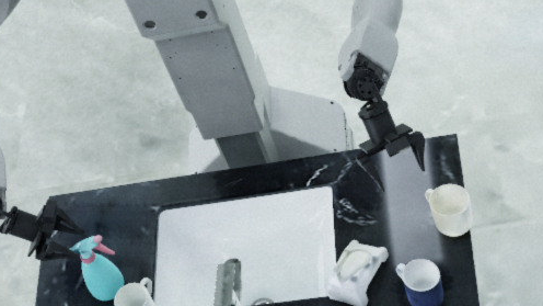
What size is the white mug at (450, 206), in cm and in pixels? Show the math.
Actual size ≈ 11.3 cm
Edges: (443, 185), (461, 234)
Size in pixels = √((461 − 443)² + (234 − 185)²) = 52 px
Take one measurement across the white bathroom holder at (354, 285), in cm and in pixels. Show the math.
Actual size ≈ 13.4 cm
Edges: (343, 301), (367, 245)
Size in pixels = √((367 − 343)² + (301 − 245)²) = 61 px
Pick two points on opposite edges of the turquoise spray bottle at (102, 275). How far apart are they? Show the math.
Actual size ≈ 7.8 cm
Edges: (87, 287), (116, 267)
Size in pixels = √((116 − 87)² + (287 − 267)²) = 35 px
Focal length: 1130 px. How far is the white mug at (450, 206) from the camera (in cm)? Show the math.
Depth = focal length × actual size ÷ size in pixels = 1130 × 11.3 ÷ 52 = 245.6 cm
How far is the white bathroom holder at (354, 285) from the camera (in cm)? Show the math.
Depth = focal length × actual size ÷ size in pixels = 1130 × 13.4 ÷ 61 = 248.2 cm
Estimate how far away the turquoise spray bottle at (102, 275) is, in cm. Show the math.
Depth = focal length × actual size ÷ size in pixels = 1130 × 7.8 ÷ 35 = 251.8 cm
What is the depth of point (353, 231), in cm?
251.8
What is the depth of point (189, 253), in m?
2.739
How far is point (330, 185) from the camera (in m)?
2.607
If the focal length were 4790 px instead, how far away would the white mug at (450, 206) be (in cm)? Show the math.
Depth = focal length × actual size ÷ size in pixels = 4790 × 11.3 ÷ 52 = 1040.9 cm
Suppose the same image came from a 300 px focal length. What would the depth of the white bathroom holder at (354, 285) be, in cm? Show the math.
Depth = focal length × actual size ÷ size in pixels = 300 × 13.4 ÷ 61 = 65.9 cm
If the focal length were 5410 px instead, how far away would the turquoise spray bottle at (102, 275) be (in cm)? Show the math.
Depth = focal length × actual size ÷ size in pixels = 5410 × 7.8 ÷ 35 = 1205.7 cm
